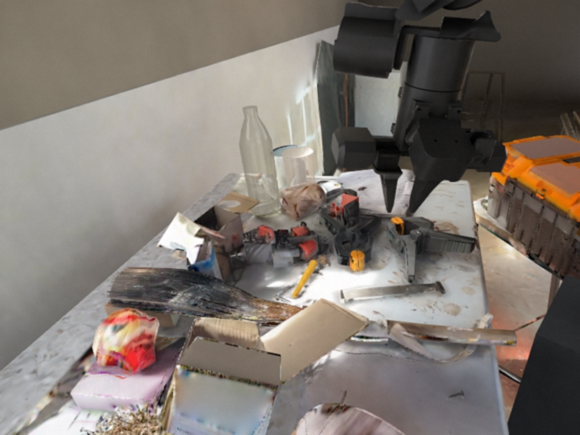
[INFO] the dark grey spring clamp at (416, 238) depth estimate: 57.4 cm.
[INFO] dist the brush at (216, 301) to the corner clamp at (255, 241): 17.5 cm.
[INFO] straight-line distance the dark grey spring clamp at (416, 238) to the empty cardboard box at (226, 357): 40.9 cm.
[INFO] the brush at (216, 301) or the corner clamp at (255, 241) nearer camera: The brush.
